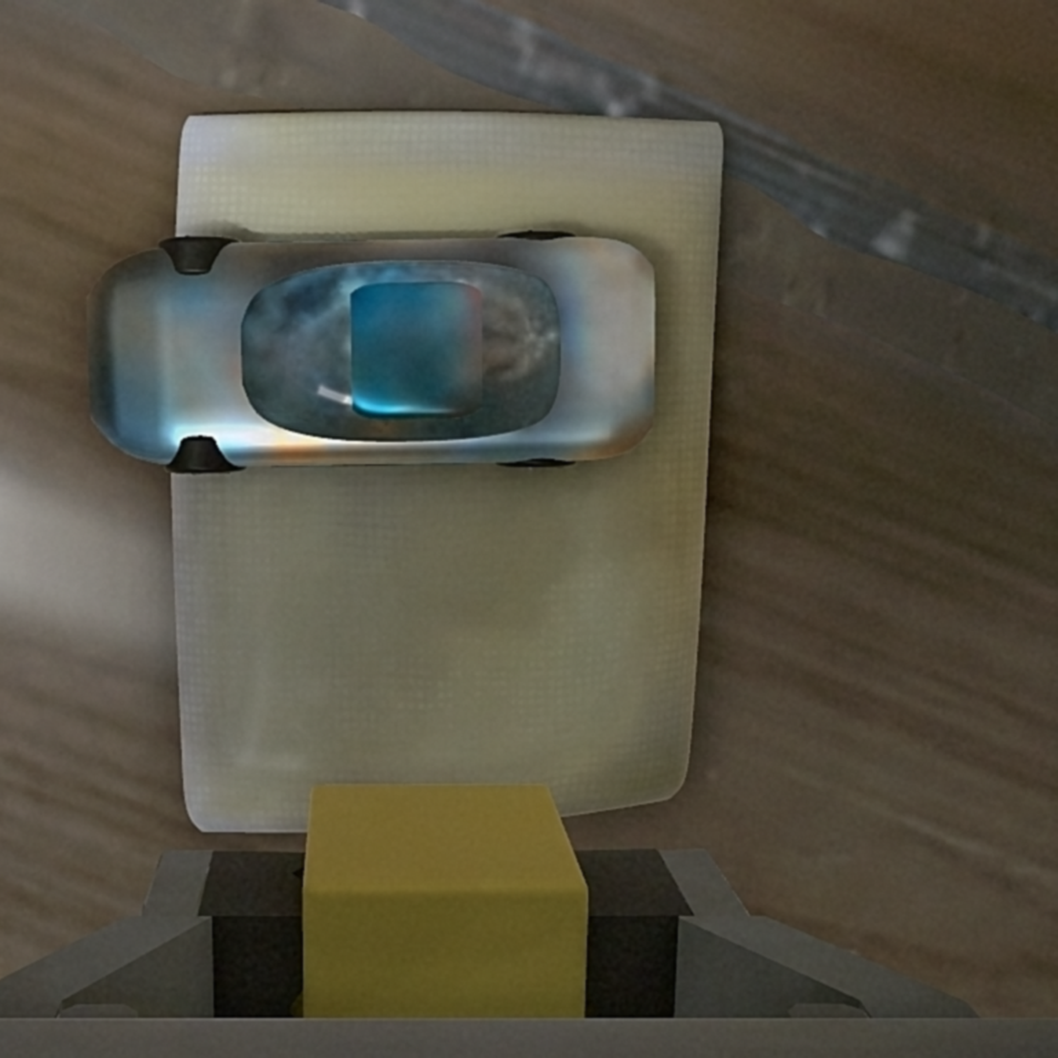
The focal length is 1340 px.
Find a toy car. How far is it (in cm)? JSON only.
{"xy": [239, 396], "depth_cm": 17.8}
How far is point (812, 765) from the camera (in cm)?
21.3
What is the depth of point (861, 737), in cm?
21.2
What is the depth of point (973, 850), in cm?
21.5
